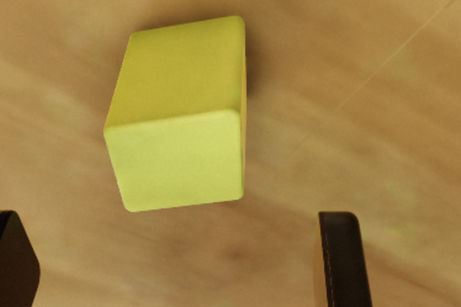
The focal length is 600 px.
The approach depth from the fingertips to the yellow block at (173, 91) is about one inch.
